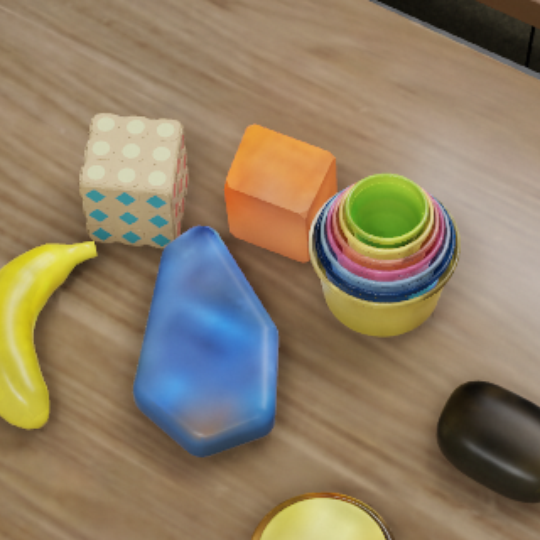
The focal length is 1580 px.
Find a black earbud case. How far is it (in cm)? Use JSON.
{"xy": [491, 431], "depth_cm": 87.9}
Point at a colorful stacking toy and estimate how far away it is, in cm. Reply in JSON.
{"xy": [380, 250], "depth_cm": 88.7}
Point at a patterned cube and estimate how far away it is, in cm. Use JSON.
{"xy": [132, 176], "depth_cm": 94.4}
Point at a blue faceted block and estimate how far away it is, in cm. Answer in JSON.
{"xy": [232, 377], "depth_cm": 90.4}
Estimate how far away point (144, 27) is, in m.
1.082
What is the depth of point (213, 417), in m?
0.890
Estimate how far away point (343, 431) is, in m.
0.913
